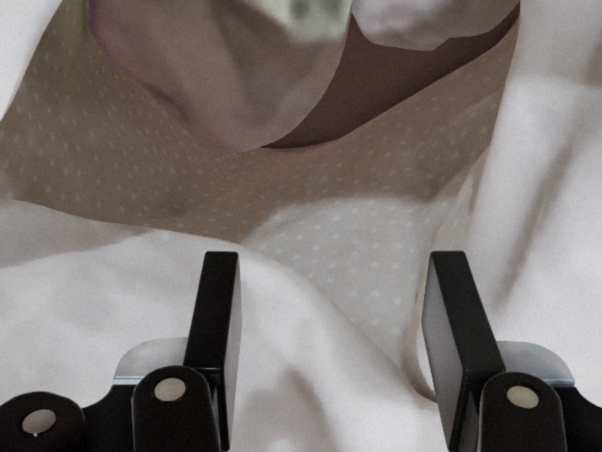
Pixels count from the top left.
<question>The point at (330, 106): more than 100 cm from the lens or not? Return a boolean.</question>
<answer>false</answer>
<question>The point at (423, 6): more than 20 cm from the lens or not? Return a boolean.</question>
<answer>true</answer>
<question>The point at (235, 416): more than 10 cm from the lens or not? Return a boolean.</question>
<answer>true</answer>
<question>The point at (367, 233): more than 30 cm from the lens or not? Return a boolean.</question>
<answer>true</answer>
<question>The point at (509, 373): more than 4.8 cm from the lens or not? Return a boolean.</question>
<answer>true</answer>
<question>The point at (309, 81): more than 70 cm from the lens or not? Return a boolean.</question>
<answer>false</answer>
